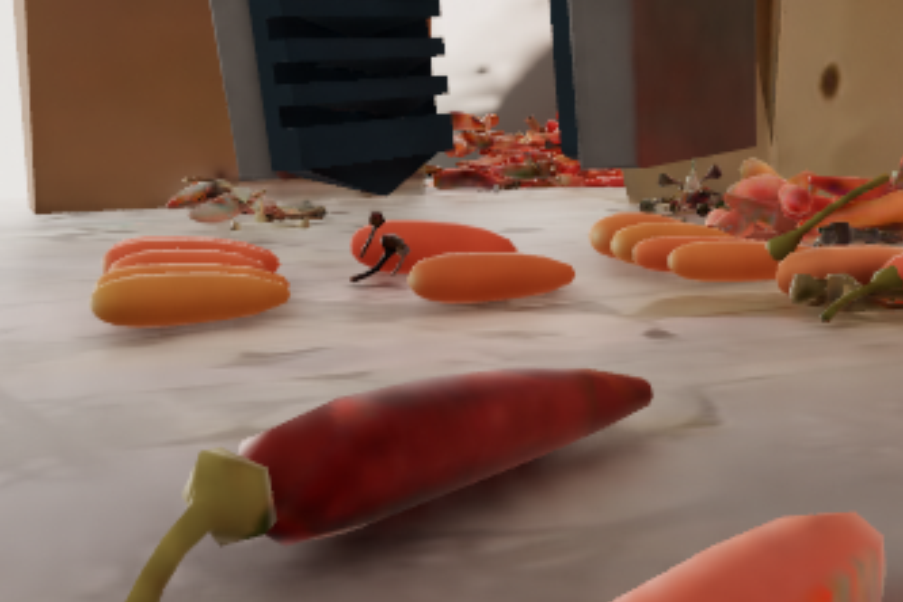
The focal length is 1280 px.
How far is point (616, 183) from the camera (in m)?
1.05
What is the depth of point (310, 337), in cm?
25.3
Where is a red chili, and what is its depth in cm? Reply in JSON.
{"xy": [343, 489], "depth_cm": 11.1}
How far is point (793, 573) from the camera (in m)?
0.08
